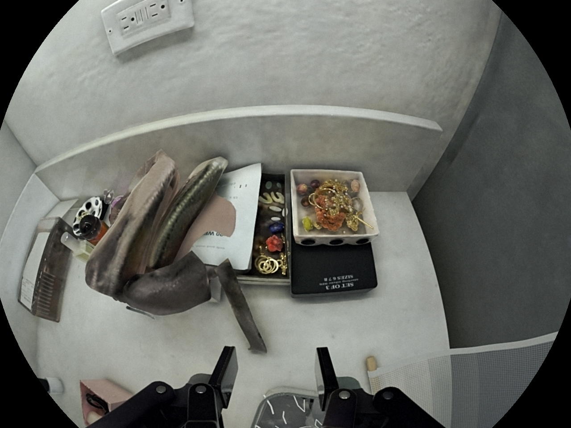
What's the depth to pixel (256, 298), in centimetres? Roughly 25.5 cm.
Find the distance between the gold hoop earrings seen at (259, 268) and the camera. Use centimetres. Roughly 23.5 cm.
Report the depth value at pixel (356, 128). Use centimetres. Roughly 24.0 cm.
If you stretched a string from pixel (265, 186) straight to the brownish plastic box seen at (59, 252), how long would it be, in centimetres? Roughly 44.6 cm.
Estimate depth: the grey bin seen at (278, 390). Use centimetres. Roughly 16.8 cm.
